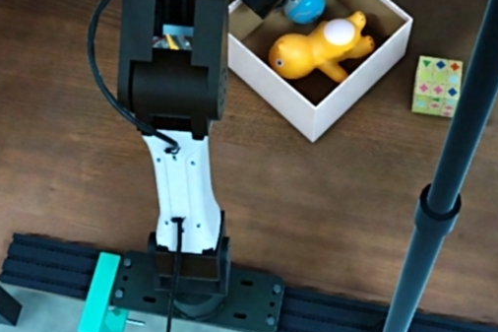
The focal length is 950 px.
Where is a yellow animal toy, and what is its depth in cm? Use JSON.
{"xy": [336, 35], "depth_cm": 124.2}
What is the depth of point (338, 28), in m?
1.245
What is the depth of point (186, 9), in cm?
86.0
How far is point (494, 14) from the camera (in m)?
0.456
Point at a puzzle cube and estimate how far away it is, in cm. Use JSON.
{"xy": [429, 98], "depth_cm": 123.2}
